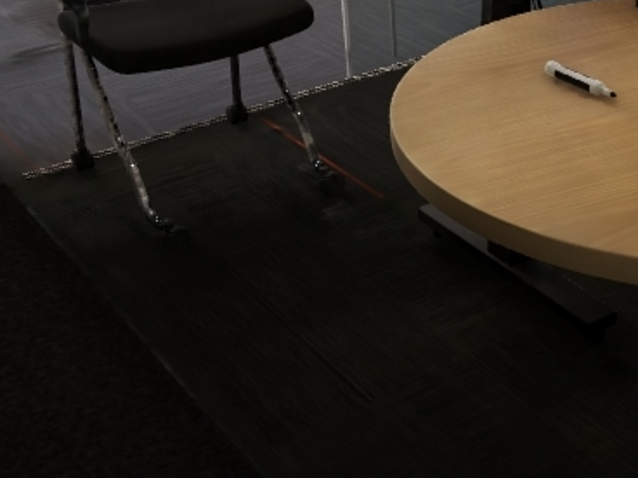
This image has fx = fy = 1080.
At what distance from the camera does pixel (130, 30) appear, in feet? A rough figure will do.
8
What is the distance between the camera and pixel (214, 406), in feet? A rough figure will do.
6
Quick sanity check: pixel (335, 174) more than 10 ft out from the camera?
No.
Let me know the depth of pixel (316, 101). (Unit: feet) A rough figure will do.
10
